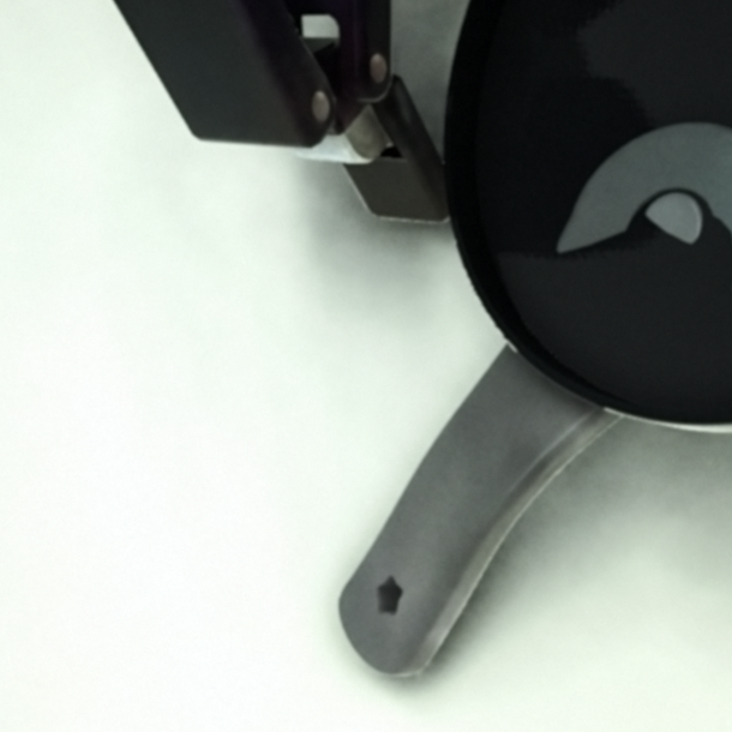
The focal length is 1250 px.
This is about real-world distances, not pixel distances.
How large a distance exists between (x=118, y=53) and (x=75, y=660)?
15.8 centimetres

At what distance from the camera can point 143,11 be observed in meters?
0.22

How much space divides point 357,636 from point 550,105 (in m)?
0.10

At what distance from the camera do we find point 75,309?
0.29m

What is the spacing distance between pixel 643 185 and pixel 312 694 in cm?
11.1

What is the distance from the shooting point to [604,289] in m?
0.20

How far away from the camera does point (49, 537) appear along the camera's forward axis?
0.26 m

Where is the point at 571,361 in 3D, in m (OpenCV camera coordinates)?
(0.034, -0.001, 0.204)

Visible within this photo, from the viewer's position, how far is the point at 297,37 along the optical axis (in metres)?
0.22

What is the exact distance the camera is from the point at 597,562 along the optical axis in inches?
9.28

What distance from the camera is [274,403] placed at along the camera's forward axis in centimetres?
26.6

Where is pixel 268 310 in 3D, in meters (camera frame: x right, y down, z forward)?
(-0.021, -0.012, 0.279)

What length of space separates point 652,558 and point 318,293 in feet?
0.31

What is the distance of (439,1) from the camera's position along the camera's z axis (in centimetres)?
31.9

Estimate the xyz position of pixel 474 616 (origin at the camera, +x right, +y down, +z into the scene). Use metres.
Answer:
(0.021, 0.047, 0.235)

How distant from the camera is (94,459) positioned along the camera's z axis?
0.876ft
